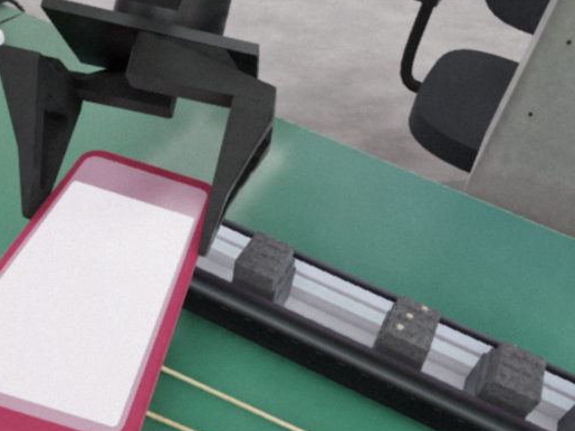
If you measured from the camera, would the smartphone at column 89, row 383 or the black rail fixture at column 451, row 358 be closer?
The smartphone.
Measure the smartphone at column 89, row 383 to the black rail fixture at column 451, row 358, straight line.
10.5 inches.
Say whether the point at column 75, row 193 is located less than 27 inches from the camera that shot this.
Yep.
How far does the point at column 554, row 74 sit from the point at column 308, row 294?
12.4 inches.
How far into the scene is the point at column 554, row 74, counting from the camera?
20.7 inches.
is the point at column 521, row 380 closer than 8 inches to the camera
Nope.
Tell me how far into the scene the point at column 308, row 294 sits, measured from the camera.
16.6 inches.
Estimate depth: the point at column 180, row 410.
13.9 inches.
